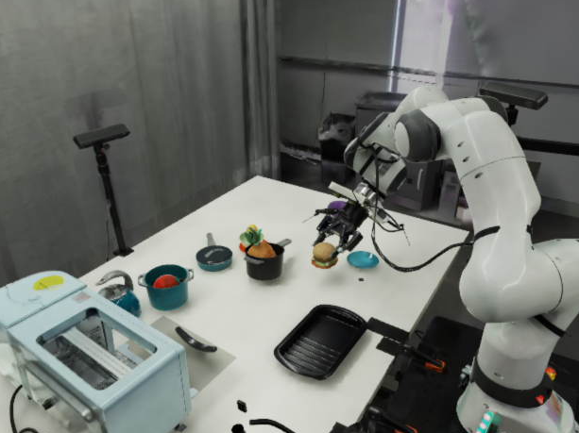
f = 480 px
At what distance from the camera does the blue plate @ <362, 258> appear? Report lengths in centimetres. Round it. 152cm
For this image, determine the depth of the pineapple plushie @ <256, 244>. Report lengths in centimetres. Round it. 137cm
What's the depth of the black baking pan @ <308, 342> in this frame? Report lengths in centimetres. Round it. 119cm
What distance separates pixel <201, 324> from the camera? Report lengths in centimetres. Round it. 124cm
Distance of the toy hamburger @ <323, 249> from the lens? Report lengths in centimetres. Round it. 136cm
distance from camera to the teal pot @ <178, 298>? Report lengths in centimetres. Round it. 128cm
